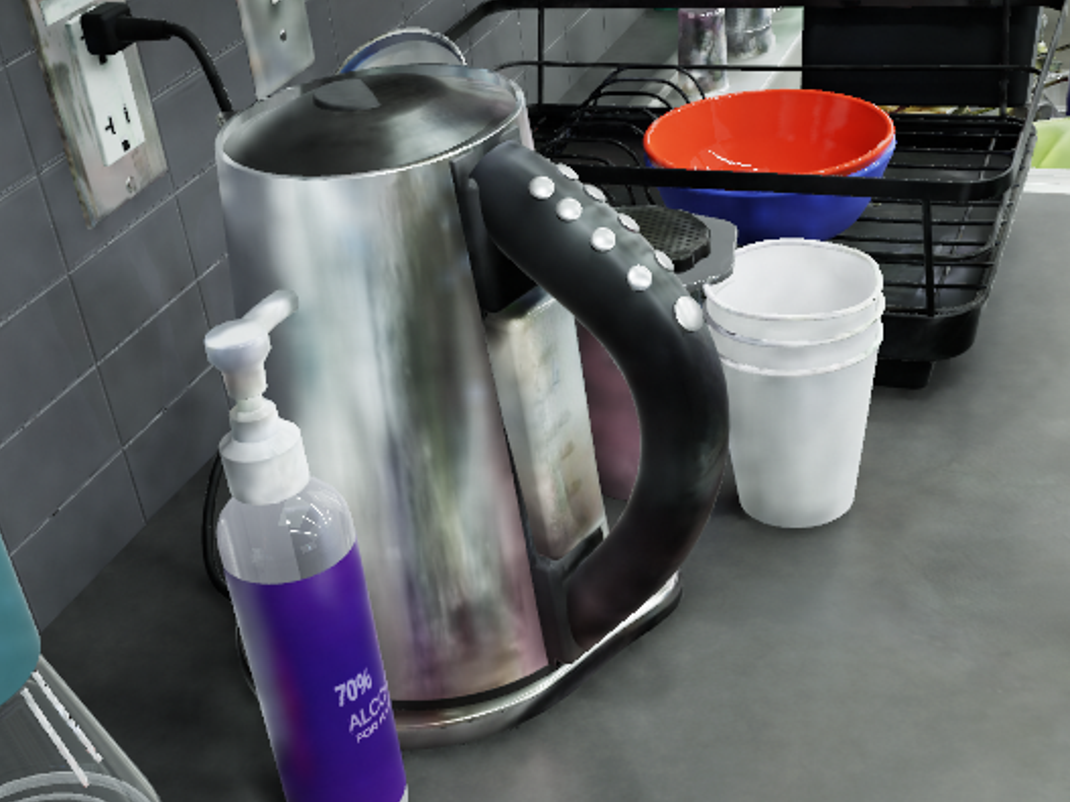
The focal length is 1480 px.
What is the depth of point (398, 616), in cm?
58.3
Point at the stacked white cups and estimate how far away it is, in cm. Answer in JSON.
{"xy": [780, 474], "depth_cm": 68.3}
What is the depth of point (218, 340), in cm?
45.8
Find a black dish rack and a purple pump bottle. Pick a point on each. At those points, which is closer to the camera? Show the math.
Black dish rack: pixel (941, 228), depth: about 88.8 cm
Purple pump bottle: pixel (321, 606), depth: about 50.1 cm
Depths: 50.1 < 88.8
Closer: purple pump bottle
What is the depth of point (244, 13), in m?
0.79
